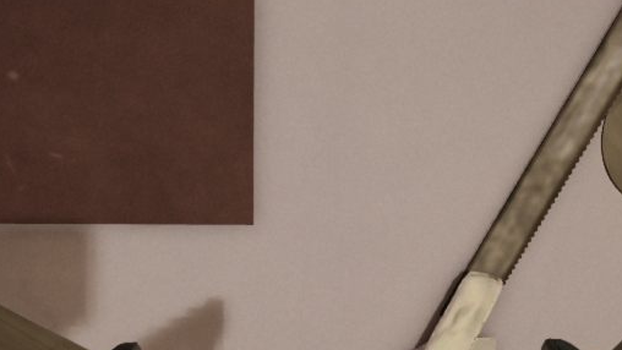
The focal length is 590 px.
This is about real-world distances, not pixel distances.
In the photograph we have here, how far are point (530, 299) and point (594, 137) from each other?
0.083 meters

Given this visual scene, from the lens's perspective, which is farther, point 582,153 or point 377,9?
point 582,153

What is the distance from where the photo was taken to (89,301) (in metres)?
0.266

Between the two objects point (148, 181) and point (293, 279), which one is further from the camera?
point (293, 279)

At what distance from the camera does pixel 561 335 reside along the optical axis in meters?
0.289

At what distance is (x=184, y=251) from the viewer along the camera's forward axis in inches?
10.28

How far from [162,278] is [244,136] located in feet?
0.253

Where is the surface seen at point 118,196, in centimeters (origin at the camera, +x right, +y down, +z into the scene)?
(-8.1, 0.9, 24.8)

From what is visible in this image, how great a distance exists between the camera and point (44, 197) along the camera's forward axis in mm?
246

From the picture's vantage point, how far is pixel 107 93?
0.234m

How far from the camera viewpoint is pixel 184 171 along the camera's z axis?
0.809 ft

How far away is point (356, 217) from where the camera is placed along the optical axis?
26.1 cm

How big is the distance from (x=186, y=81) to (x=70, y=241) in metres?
0.089

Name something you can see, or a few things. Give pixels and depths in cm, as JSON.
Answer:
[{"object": "reddish-brown rectangular sheet", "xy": [82, 124], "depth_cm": 23.7}]

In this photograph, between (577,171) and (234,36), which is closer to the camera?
(234,36)

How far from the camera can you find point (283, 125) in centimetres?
24.5

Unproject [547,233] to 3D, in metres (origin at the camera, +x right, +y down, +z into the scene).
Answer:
(0.111, 0.027, 0.270)

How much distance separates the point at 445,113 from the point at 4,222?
19.1 centimetres
